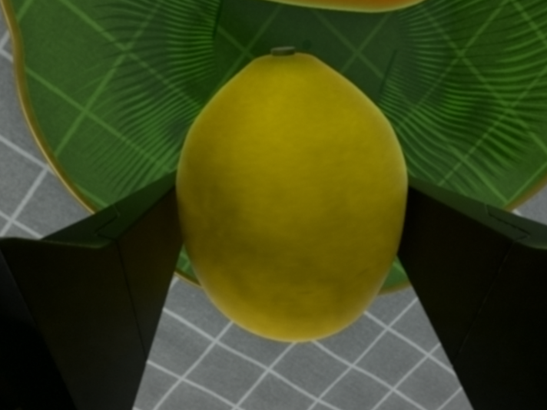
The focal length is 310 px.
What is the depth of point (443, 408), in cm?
24.0
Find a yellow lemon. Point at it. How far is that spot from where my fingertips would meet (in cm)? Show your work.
Where the fingertips would meet: pixel (277, 182), depth ≈ 10.9 cm
Yellow lemon: pixel (335, 163), depth ≈ 6.2 cm
Ahead = object depth - fingertip depth = 6.2 - 10.9 = -4.7 cm
Right of the fingertips ≈ 0.7 cm
Down from the fingertips ≈ -0.5 cm
Straight-line distance = √(ahead² + right² + down²) = √((-4.7)² + 0.7² + (-0.5)²) = 4.8 cm
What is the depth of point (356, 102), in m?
0.069
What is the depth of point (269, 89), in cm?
6.8
